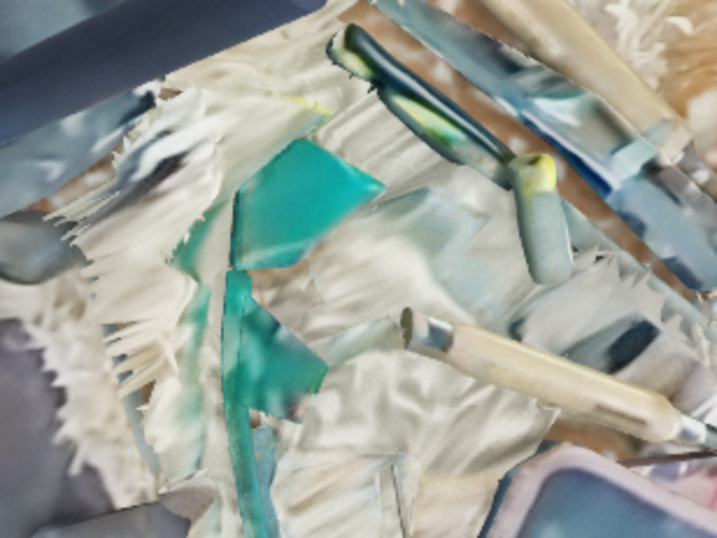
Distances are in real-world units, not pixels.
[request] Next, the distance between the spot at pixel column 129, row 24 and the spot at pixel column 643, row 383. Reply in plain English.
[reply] That's roughly 293 mm.
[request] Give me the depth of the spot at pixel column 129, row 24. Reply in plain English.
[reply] Close to 462 mm.
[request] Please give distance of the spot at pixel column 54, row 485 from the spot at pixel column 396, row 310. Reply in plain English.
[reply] The distance is about 175 mm.
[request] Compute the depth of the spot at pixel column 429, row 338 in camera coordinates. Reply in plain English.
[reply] I'd say 563 mm.
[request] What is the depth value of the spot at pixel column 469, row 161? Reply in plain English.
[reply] About 573 mm.
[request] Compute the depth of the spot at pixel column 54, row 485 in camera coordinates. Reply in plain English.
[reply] It's about 548 mm away.
